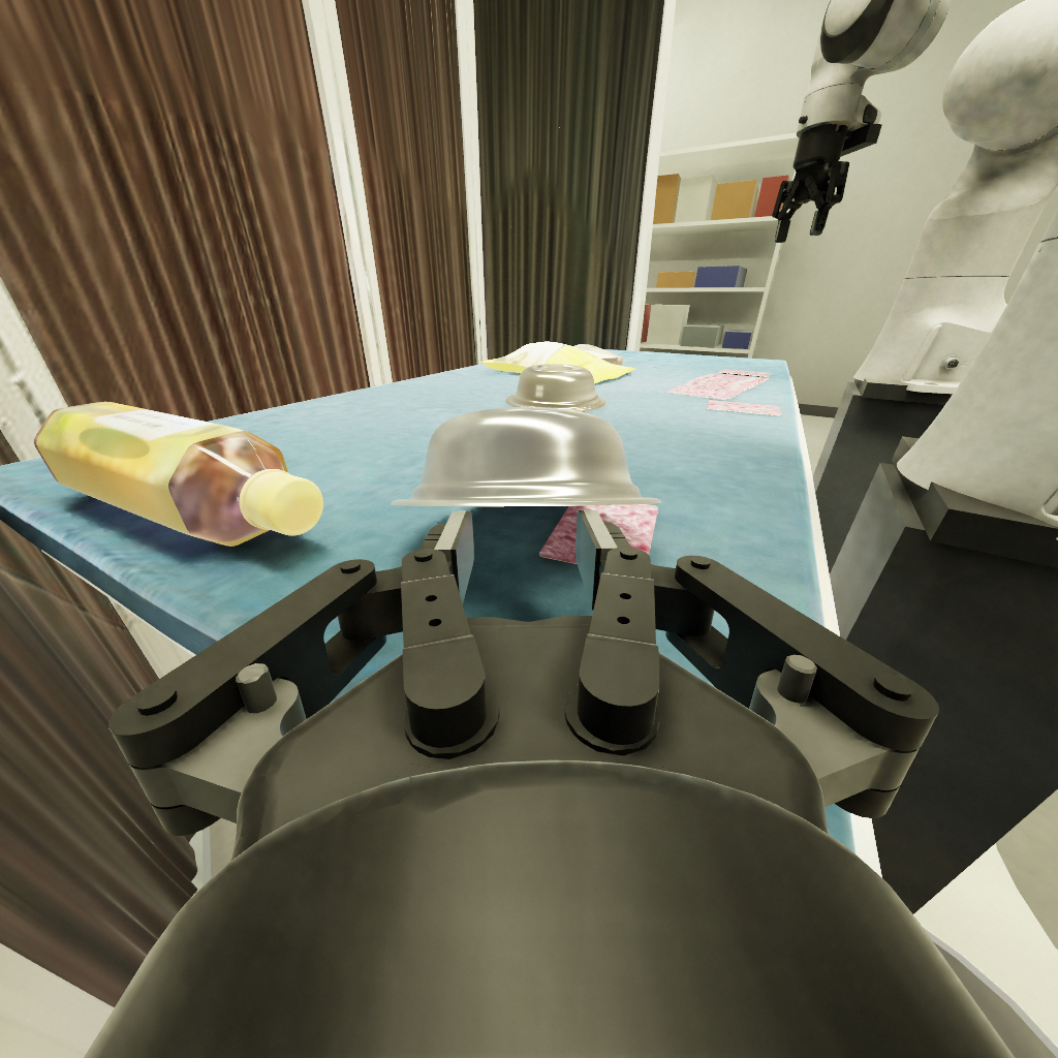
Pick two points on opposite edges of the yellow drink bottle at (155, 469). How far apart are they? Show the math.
Physical size: about 6.2 cm
Opposite edges: (140, 516), (174, 415)
Apparent size = sqrt((174 - 140)^2 + (516 - 415)^2) = 107 px
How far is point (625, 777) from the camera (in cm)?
2.9
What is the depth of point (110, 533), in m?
0.241
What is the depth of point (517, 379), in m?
0.717
